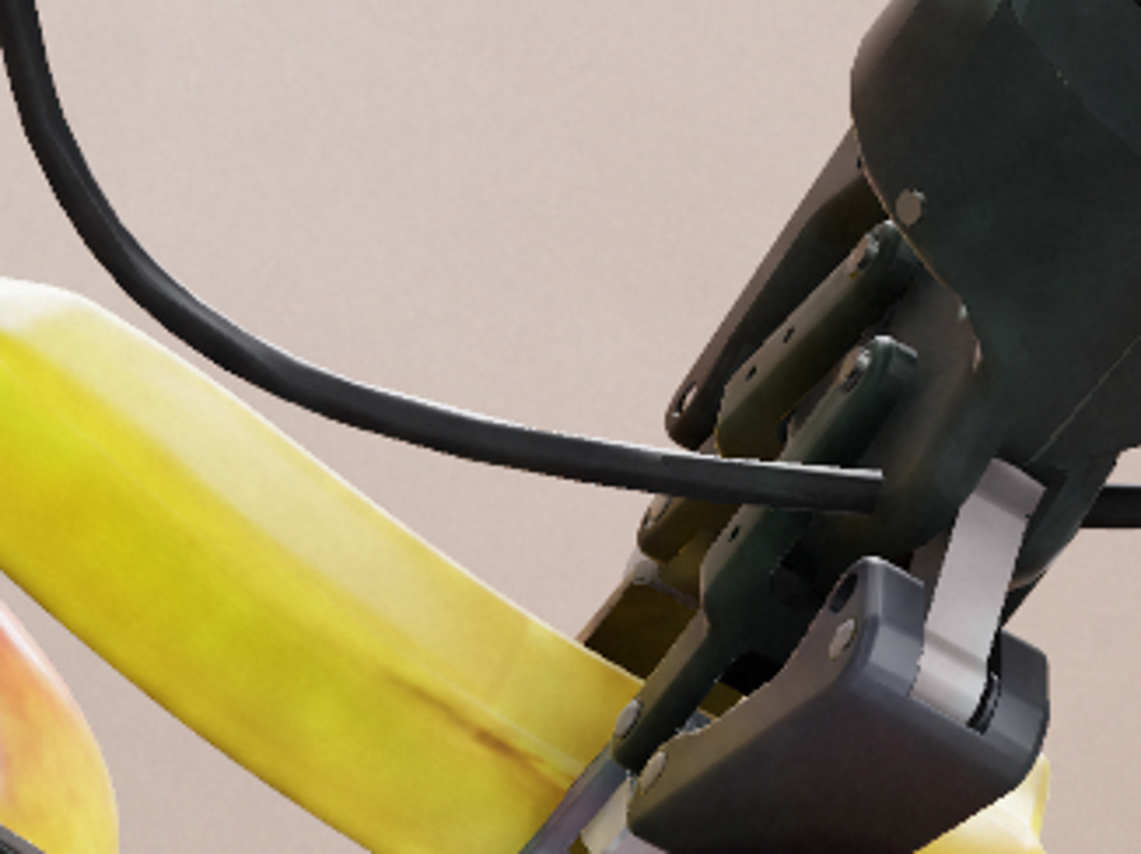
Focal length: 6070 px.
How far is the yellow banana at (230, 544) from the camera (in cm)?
83.4
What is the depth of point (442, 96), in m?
1.332
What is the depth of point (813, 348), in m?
0.790
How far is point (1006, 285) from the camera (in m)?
0.729
